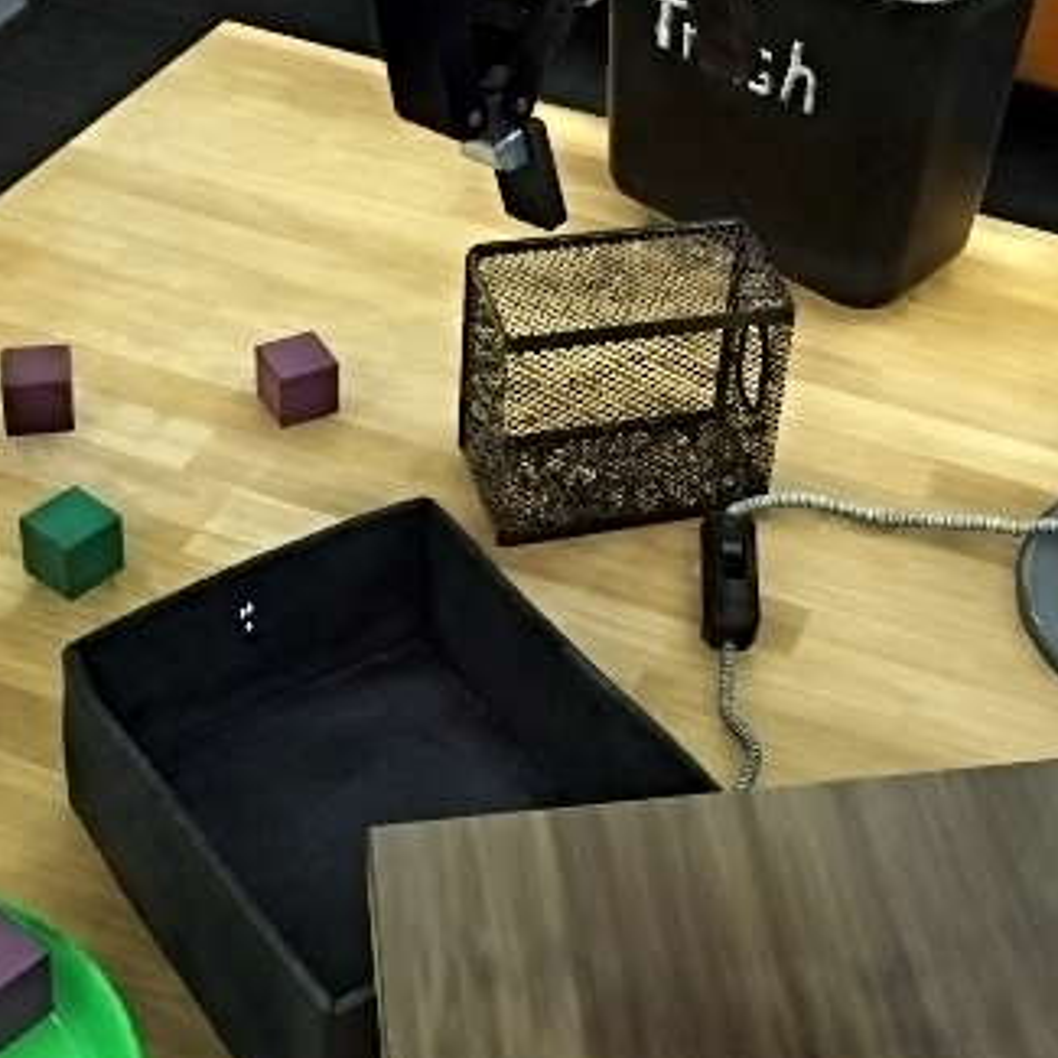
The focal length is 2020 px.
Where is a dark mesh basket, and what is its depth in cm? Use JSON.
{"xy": [476, 431], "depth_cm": 77.4}
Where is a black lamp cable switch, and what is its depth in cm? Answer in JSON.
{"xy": [730, 607], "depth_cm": 72.9}
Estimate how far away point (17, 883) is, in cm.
61.5
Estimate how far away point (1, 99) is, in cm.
237.6
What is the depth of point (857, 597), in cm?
76.4
